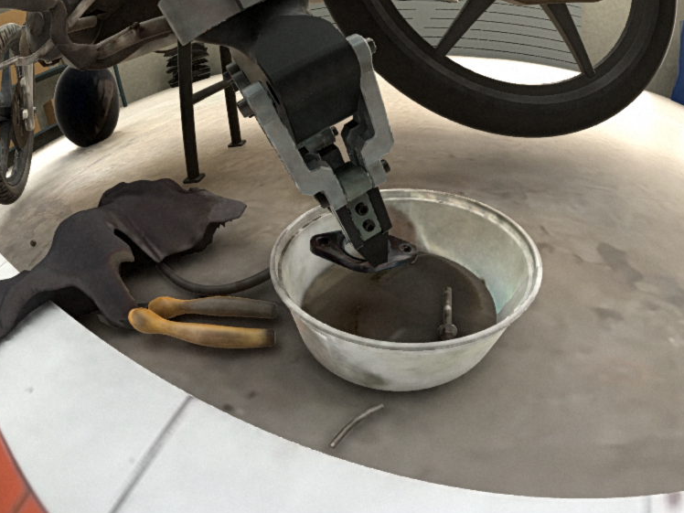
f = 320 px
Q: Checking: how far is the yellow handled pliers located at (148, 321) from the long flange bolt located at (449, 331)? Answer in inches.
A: 7.7 inches
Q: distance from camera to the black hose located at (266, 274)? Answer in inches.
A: 9.5 inches
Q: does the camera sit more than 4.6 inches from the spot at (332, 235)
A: yep
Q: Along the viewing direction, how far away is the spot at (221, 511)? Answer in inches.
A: 3.5 inches
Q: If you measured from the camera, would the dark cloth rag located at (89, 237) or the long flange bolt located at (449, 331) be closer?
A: the long flange bolt
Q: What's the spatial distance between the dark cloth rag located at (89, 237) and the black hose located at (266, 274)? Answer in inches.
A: 6.2 inches
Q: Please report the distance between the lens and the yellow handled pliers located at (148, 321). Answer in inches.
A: 7.6 inches
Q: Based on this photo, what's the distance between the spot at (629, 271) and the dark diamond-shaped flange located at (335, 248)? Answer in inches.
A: 10.7 inches
